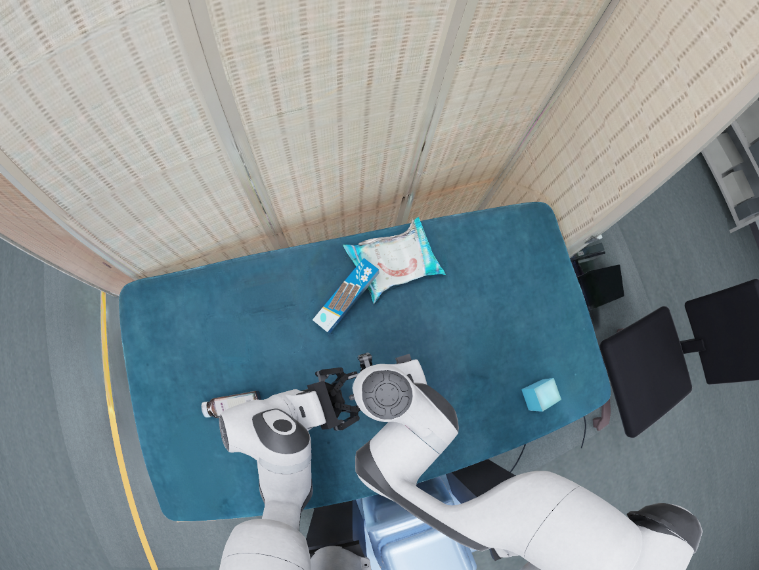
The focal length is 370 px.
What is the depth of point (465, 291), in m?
1.017
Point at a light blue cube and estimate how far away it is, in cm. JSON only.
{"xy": [542, 394], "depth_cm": 88.9}
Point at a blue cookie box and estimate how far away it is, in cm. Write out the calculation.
Location: (326, 319)
Endpoints: (321, 326), (372, 264)
Apparent size = sqrt((372 - 321)**2 + (326 - 264)**2) = 80 px
Physical size ~ 20.4 cm
Depth = focal length * physical size / apparent size = 370 * 20.4 / 80 = 94.3 cm
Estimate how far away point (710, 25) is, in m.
0.457
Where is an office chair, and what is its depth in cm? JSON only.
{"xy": [746, 323], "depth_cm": 106.0}
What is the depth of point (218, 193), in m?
0.791
